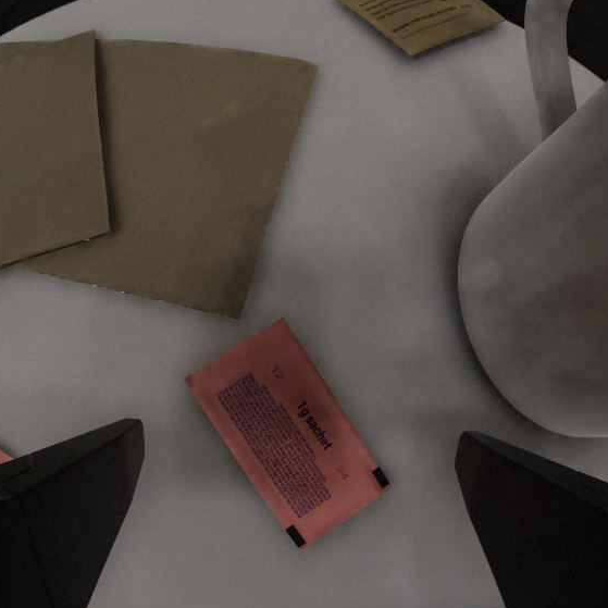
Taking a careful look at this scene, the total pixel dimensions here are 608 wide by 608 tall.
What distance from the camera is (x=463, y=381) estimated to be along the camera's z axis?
0.143 m

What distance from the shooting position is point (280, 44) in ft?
0.568

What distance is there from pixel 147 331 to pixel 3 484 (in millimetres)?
87

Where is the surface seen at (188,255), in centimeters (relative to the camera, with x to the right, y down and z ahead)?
(-3.7, -1.6, 14.6)

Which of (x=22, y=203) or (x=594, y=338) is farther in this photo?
(x=22, y=203)

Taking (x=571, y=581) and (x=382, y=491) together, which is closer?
(x=571, y=581)

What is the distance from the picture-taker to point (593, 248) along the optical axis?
0.265 ft

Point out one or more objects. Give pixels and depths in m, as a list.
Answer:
- pink packet [311,463]: 0.131 m
- tan packet [411,1]: 0.178 m
- brown paper [214,188]: 0.152 m

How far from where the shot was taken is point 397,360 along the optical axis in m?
0.143

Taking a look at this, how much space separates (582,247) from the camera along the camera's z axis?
0.276 ft

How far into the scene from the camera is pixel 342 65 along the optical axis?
172 mm

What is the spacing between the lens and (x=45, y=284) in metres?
0.143

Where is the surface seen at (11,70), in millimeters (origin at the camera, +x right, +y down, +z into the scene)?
(-127, -108, 161)

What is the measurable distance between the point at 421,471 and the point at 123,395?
9.6 centimetres

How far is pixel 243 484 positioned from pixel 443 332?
0.079 metres

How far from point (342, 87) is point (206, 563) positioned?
0.575 feet

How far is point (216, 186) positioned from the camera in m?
0.152

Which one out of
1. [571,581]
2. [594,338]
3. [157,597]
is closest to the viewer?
[571,581]
